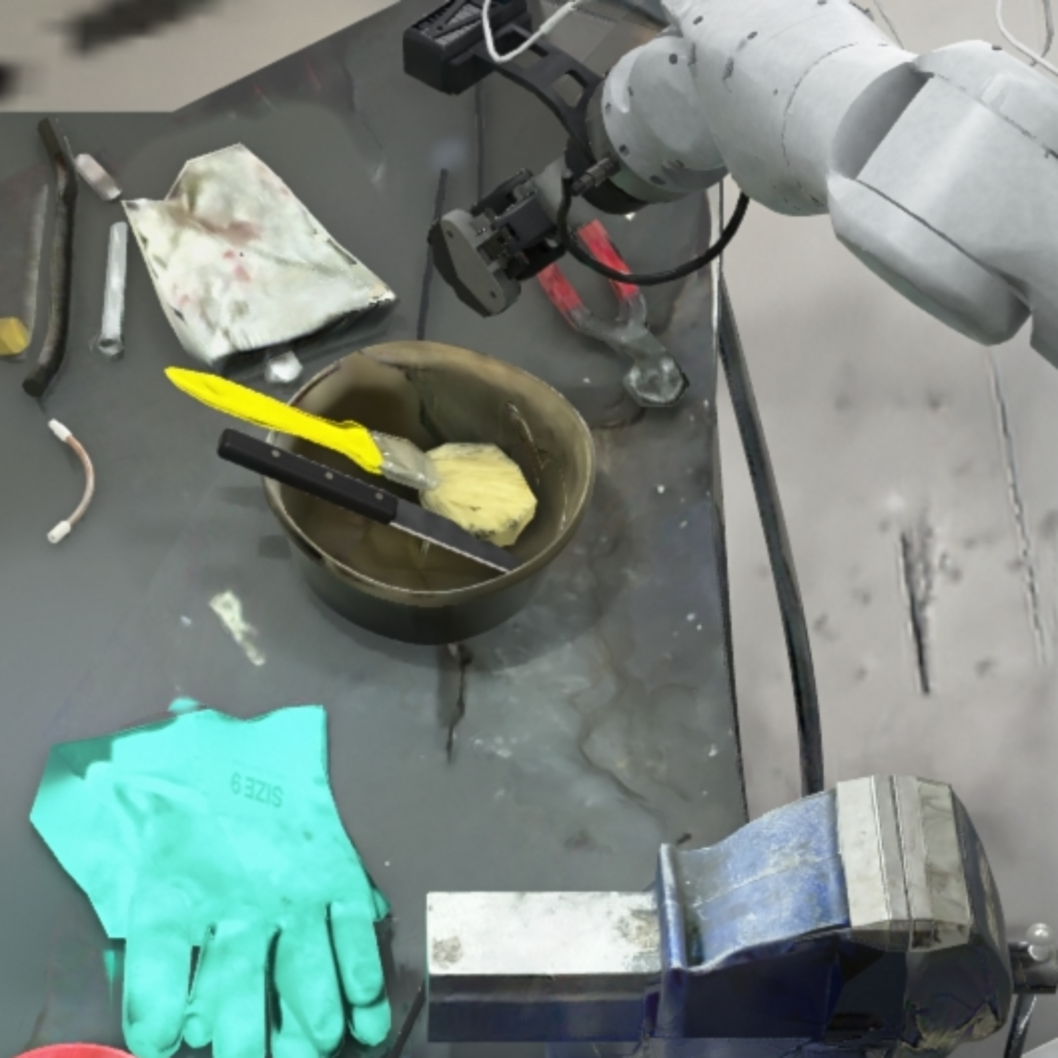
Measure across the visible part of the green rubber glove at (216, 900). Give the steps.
Actual span: about 13.7 cm
Endpoints: (110, 937), (356, 852)
Span in the image = sqrt((356 - 110)^2 + (937 - 852)^2) = 260 px
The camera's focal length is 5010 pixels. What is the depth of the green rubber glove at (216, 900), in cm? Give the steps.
Depth = focal length * actual span / span in the image = 5010 * 13.7 / 260 = 264.0 cm
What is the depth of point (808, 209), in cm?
241.1
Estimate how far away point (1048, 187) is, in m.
2.21
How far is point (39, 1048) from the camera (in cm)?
246.8
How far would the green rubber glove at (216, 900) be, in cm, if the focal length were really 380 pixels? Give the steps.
Depth = focal length * actual span / span in the image = 380 * 13.7 / 260 = 20.0 cm
